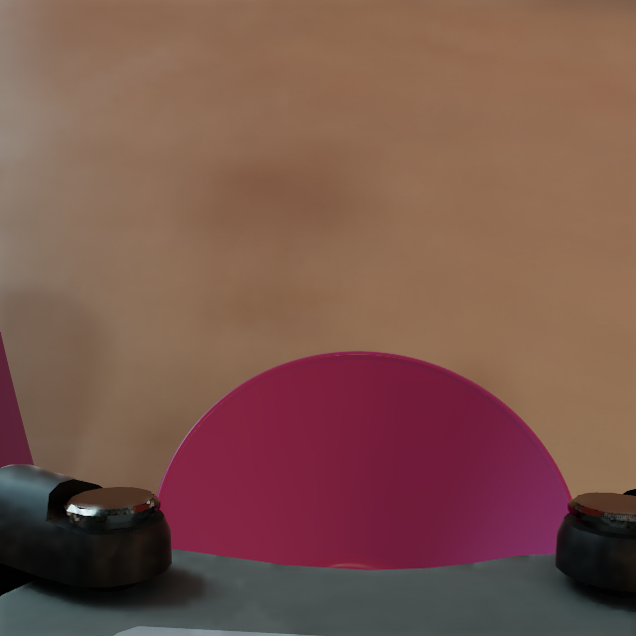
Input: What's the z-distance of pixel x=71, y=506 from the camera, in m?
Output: Approximately 0.061 m.
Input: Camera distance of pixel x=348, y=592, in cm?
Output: Close to 6.1 cm.
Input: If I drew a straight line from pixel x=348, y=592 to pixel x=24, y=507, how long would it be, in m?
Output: I get 0.028 m.
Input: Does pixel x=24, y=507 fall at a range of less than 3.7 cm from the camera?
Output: Nope
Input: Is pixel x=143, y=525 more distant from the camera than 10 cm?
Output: Nope
